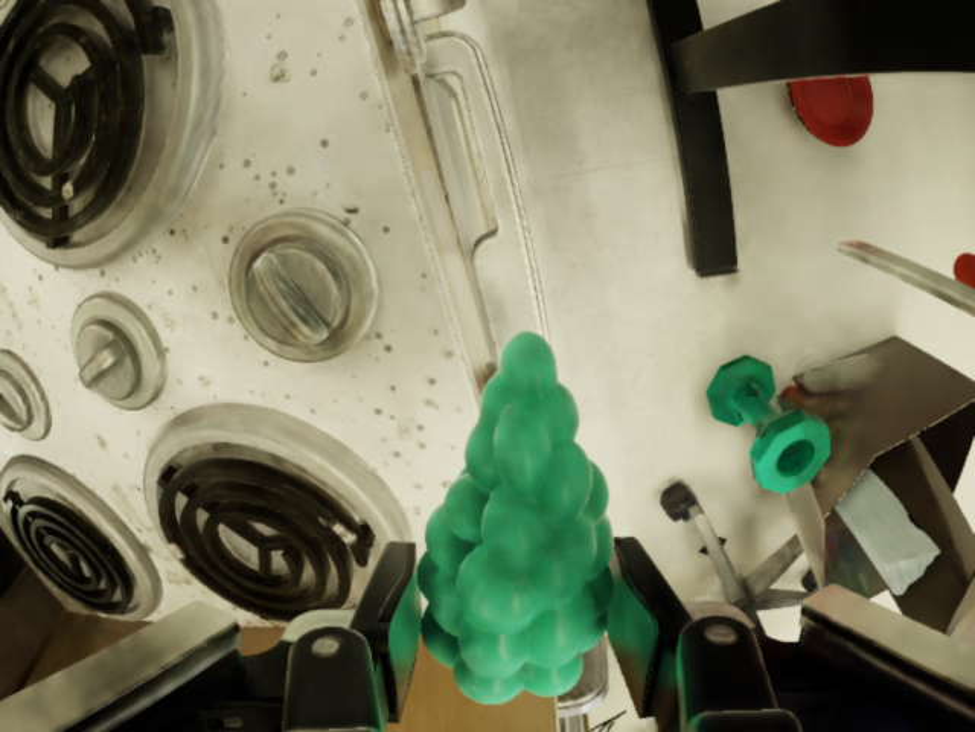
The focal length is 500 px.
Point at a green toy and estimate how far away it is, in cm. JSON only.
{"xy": [511, 560], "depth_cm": 7.5}
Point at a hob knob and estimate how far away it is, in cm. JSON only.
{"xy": [274, 301], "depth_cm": 14.1}
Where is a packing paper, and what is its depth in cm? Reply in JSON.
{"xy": [887, 523], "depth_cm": 50.3}
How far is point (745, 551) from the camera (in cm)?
100.7
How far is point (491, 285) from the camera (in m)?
0.295
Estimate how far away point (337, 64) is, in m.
0.129
